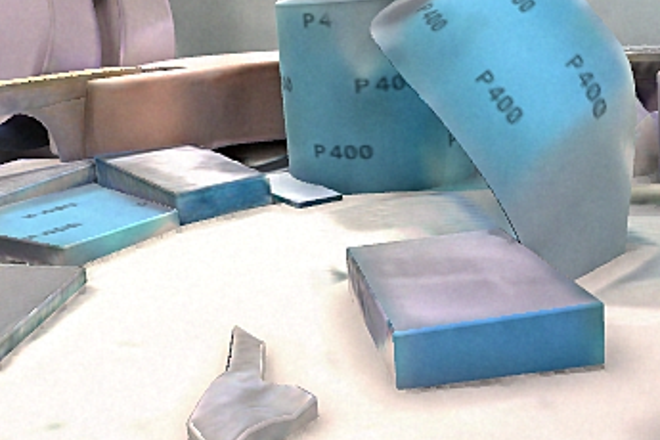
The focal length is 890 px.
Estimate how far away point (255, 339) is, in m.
0.364
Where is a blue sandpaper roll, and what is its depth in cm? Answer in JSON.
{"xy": [521, 31], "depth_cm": 46.4}
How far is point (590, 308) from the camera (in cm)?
31.8
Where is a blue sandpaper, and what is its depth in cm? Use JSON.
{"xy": [87, 234], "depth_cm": 51.1}
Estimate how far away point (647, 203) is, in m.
0.501
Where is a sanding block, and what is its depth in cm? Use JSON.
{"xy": [500, 299], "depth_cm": 33.2}
